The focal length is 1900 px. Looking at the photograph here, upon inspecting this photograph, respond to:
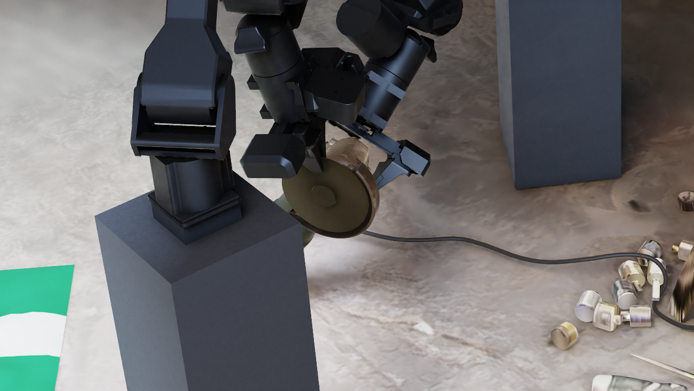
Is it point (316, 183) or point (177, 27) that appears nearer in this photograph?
point (177, 27)

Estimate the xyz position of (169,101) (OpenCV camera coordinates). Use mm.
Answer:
(-158, -84, 1691)

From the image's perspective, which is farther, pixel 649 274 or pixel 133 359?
pixel 649 274

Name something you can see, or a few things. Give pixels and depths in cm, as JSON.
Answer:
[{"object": "thin awl", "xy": [689, 374], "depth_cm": 217.0}, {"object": "metal cylinder", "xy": [605, 319], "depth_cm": 223.9}, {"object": "black power cord", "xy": [367, 232], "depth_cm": 241.7}]

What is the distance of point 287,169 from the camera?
197.4 cm

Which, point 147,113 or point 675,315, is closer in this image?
point 147,113

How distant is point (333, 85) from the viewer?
1.996 m

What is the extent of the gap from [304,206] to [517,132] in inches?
16.64

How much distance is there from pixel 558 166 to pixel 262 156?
62.4 centimetres

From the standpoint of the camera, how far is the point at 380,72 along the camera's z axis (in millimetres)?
2206

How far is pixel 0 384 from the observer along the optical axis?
88.66 inches

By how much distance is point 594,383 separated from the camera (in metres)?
2.139

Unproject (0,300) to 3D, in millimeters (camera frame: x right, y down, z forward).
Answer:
(-437, 132, 2400)

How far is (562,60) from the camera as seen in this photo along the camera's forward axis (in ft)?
7.864

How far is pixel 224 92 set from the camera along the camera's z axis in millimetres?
1690

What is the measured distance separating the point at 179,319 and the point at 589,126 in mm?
896

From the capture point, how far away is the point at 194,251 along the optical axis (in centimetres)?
172.7

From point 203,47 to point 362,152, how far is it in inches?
19.06
